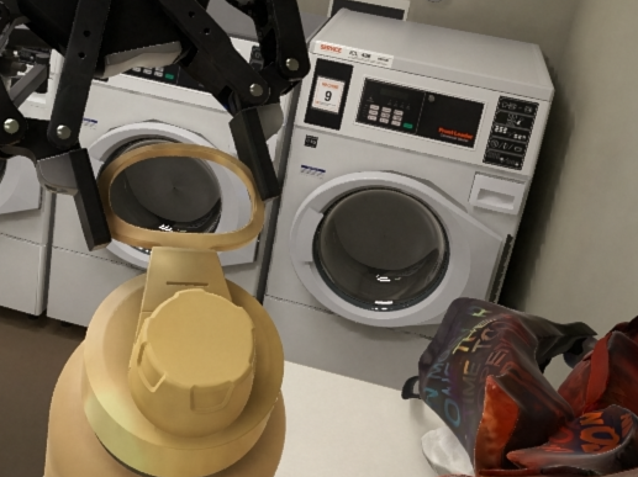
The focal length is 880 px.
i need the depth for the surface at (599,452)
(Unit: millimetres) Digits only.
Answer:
930
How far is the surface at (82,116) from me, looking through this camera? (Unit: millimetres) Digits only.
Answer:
326
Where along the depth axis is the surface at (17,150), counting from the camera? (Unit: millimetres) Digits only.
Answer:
329
